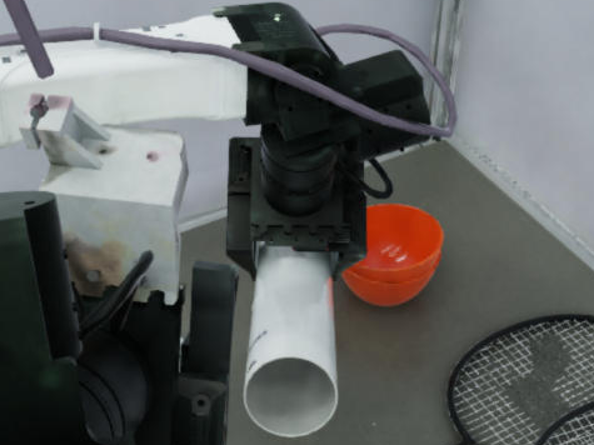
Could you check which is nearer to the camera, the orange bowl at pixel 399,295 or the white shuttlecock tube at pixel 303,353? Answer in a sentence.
Of the white shuttlecock tube at pixel 303,353 and the orange bowl at pixel 399,295, the one nearer the lens is the white shuttlecock tube.
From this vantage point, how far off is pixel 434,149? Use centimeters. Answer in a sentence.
The picture puts pixel 434,149 at a depth of 134.8 cm.
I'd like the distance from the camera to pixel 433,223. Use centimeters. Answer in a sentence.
The distance from the camera to pixel 433,223 is 111.0 cm.
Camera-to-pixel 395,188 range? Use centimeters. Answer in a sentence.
As far as I can tell, pixel 395,188 is 128.4 cm from the camera.
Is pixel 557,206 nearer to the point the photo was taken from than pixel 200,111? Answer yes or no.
No
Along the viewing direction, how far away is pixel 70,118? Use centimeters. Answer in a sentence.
In camera coordinates, pixel 70,118 has a depth of 42.1 cm.
